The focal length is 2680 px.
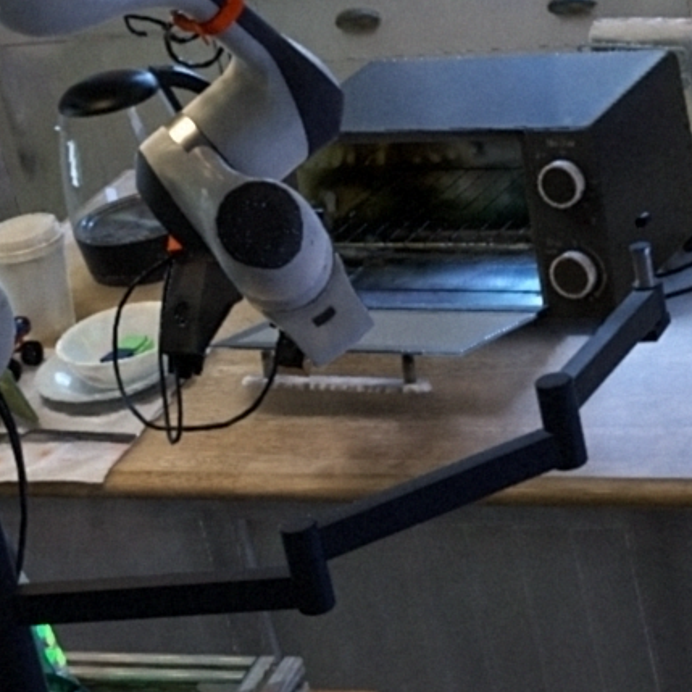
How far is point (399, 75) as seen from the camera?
2750mm

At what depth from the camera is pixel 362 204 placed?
277.3cm

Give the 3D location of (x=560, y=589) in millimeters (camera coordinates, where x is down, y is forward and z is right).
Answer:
(215, 2384, 190)

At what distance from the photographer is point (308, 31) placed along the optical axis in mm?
4151

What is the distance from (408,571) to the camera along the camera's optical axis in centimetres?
244.7

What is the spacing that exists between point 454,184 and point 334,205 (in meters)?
0.156

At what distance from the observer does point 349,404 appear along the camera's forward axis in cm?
253.7

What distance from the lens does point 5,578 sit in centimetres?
165.3

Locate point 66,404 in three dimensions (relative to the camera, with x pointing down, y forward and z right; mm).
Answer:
(58, 2674, -278)

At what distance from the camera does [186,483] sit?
2.466m

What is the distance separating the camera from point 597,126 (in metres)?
2.492

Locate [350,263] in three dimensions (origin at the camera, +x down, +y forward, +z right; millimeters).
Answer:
(-85, 2763, 5)

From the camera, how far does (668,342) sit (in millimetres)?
2509
